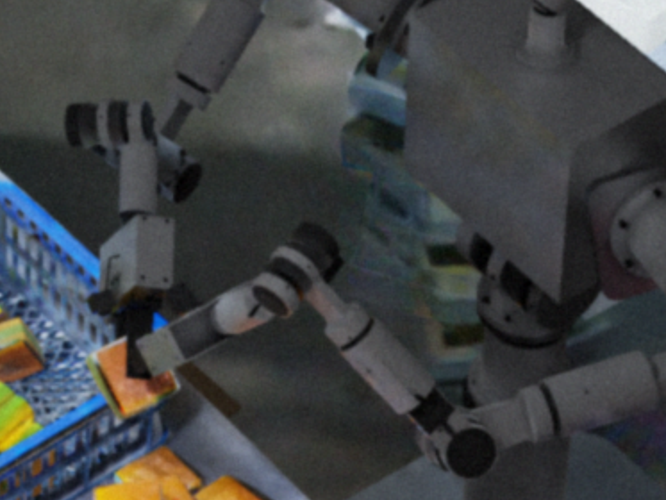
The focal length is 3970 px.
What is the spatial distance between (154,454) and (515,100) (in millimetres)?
610

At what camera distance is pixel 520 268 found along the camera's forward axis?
4604 millimetres

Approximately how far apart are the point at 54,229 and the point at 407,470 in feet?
2.63

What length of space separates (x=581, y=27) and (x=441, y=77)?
0.555 feet

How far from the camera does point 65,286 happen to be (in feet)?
15.66

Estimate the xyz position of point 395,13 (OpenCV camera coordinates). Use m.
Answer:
(0.073, -0.275, 4.616)

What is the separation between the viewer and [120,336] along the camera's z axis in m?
4.45

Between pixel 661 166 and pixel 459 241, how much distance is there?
41.5cm

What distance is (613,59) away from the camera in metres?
4.50

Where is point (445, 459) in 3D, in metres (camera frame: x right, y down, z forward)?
(0.119, 0.221, 4.185)

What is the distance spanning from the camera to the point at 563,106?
444.7cm

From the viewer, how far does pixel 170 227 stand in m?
4.41

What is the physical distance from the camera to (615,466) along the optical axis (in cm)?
534.8

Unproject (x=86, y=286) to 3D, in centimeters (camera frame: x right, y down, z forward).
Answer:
(-29.4, 4.4, 473.1)

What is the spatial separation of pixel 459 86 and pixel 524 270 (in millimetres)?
233

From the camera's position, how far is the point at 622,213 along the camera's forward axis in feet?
14.47

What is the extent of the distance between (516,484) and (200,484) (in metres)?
0.49

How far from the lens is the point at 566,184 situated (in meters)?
4.44
